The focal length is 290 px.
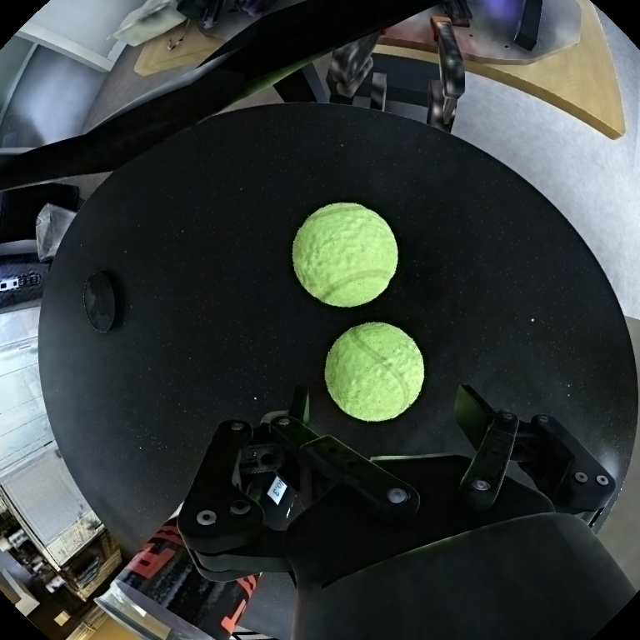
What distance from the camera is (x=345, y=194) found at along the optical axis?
20.9cm

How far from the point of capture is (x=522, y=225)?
0.18m

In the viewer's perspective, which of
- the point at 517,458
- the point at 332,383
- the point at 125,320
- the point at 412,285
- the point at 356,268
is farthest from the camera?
the point at 125,320

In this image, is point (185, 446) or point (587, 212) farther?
point (587, 212)

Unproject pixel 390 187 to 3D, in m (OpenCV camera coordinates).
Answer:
(0.054, -0.102, 0.200)

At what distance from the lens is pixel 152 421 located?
0.997ft

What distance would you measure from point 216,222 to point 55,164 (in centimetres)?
24.9

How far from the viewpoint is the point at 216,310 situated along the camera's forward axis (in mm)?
252

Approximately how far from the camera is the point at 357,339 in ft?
0.58

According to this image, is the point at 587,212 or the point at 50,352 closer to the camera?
the point at 50,352

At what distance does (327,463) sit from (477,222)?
0.20 metres

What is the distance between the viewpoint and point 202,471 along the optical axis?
0.08 m

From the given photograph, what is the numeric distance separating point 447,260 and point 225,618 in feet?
0.91

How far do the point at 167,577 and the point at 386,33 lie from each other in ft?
1.45

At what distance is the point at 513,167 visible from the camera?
2.498 ft

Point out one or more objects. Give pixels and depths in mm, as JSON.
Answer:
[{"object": "tennis ball", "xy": [374, 360], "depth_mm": 164}, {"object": "black lid", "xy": [97, 289], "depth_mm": 280}]

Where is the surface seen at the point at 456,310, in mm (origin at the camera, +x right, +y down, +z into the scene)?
(105, -7, 206)

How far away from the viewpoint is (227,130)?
0.22m
